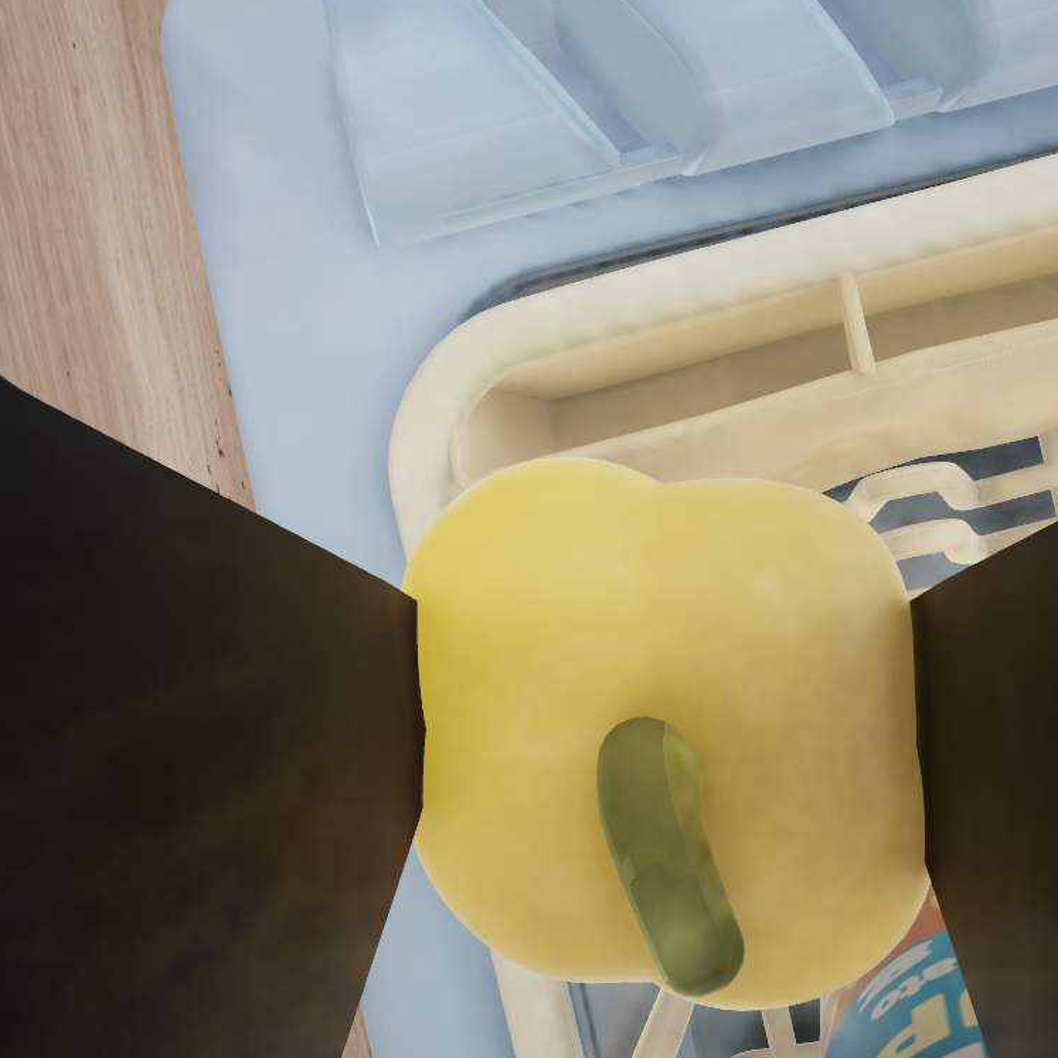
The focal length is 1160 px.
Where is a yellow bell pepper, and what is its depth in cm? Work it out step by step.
Position in the image: (718, 800)
Edge pixels: (654, 479), (677, 996)
Apparent size = √((677 − 654)² + (996 − 479)²) = 518 px
True size ≈ 4.0 cm
Depth = focal length × true size / apparent size = 1160 × 4.0 / 518 = 9.0 cm
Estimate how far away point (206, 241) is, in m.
0.162
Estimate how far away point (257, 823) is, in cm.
6.3
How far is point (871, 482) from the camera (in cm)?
15.7
